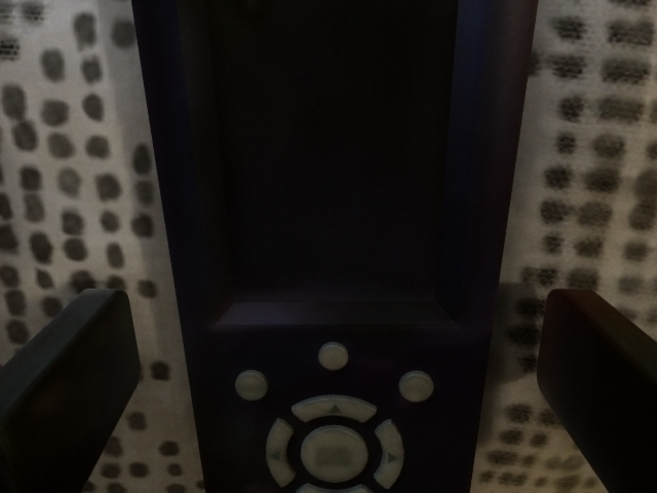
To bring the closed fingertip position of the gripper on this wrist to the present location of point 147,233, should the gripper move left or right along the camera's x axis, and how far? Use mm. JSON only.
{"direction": "left", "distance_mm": 41}

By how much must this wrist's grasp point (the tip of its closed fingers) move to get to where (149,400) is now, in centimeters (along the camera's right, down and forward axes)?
(-4.6, 2.6, 1.5)

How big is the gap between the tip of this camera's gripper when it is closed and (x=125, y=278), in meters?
0.047

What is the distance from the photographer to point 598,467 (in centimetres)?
7.1

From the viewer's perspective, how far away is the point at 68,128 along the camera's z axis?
94 millimetres

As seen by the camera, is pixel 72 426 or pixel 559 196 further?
pixel 559 196

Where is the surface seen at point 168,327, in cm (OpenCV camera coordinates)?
(-3.7, 1.9, 10.7)

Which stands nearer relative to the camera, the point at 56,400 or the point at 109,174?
the point at 56,400

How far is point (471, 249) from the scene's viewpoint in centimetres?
7.7

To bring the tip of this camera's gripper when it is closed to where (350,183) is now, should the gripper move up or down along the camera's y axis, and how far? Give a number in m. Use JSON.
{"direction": "up", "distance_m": 0.023}

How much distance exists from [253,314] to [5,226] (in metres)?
0.062

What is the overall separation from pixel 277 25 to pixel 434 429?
0.077 metres

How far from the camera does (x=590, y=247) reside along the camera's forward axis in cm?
9.1

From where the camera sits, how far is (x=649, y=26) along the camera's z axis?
0.083 meters

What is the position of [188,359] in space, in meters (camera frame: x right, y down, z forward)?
(-0.027, 0.022, 0.088)

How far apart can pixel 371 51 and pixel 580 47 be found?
4.1 cm

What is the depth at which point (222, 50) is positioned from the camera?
0.239 ft

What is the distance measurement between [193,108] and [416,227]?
4.2 centimetres

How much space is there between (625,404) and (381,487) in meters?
0.050

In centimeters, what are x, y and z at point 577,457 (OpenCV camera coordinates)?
(5.8, 4.9, 10.8)

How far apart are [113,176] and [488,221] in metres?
0.075

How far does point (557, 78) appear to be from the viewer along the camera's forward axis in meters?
0.084

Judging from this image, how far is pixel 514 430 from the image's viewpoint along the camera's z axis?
0.344 feet

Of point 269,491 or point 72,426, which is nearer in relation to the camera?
point 72,426

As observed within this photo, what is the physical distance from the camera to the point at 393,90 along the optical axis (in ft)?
0.240
